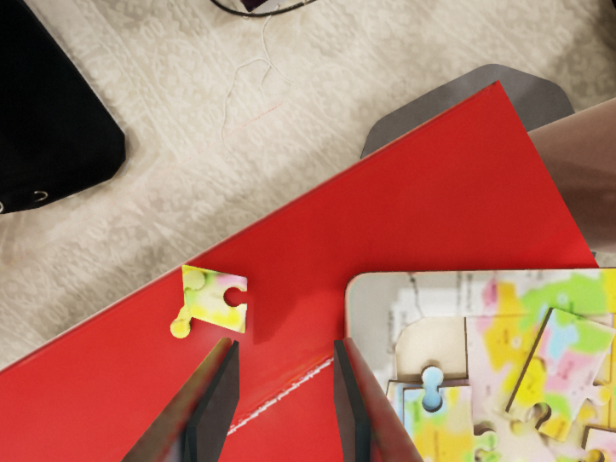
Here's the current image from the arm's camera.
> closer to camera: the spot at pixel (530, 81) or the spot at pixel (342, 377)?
spot at pixel (342, 377)
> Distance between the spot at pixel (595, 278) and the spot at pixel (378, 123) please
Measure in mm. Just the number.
546
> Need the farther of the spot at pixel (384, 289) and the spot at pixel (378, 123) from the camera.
spot at pixel (378, 123)
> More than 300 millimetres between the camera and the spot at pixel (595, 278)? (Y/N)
N
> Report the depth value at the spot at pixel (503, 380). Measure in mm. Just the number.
126
